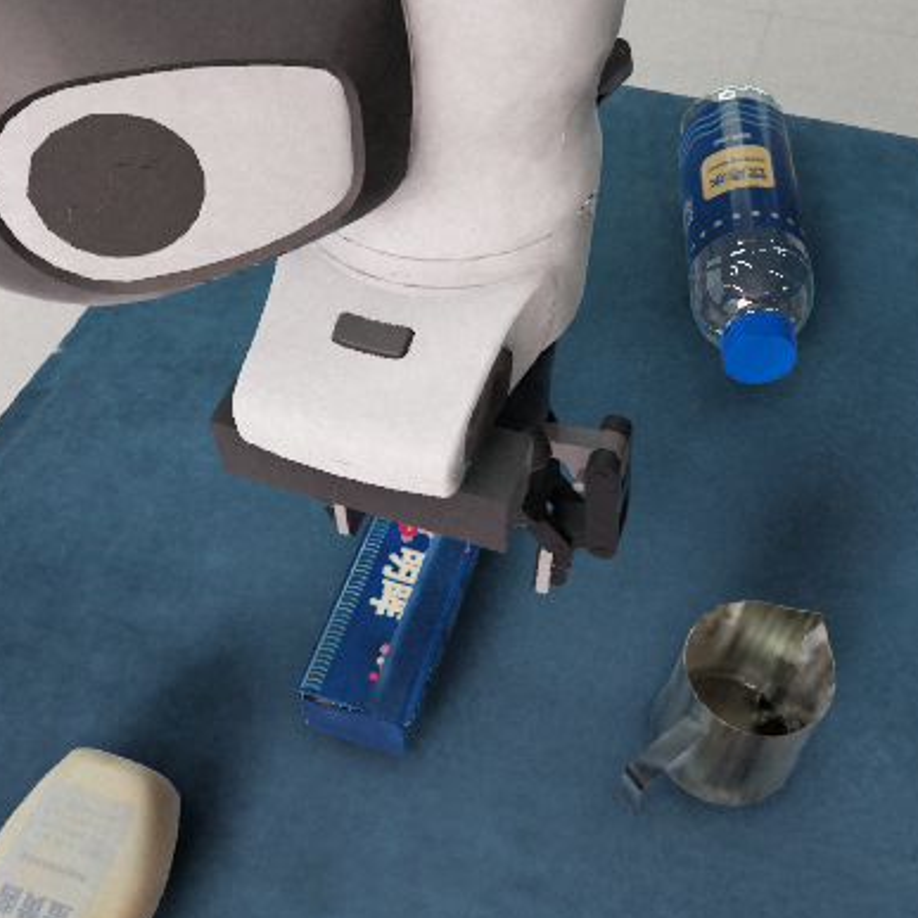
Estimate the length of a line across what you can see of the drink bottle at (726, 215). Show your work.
Actual size ≈ 6.8 cm
Endpoints: (683, 220), (801, 209)
Size in the image = √((801 - 683)² + (220 - 209)²) = 119 px
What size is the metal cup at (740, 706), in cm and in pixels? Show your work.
Actual size ≈ 9.5 cm
Endpoints: (695, 796), (790, 607)
Size in the image = √((790 - 695)² + (796 - 607)²) = 212 px
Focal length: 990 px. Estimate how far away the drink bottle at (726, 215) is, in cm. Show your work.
Distance = focal length × actual size / size in the image = 990 × 6.8 / 119 = 56.6 cm
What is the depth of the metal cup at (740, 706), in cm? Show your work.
Distance = focal length × actual size / size in the image = 990 × 9.5 / 212 = 44.4 cm
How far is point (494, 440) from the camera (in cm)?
27.9
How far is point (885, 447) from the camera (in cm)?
55.3
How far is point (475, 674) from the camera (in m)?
0.48
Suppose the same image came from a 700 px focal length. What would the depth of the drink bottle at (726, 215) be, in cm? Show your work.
Distance = focal length × actual size / size in the image = 700 × 6.8 / 119 = 40.0 cm
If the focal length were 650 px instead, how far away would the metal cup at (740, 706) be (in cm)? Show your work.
Distance = focal length × actual size / size in the image = 650 × 9.5 / 212 = 29.1 cm
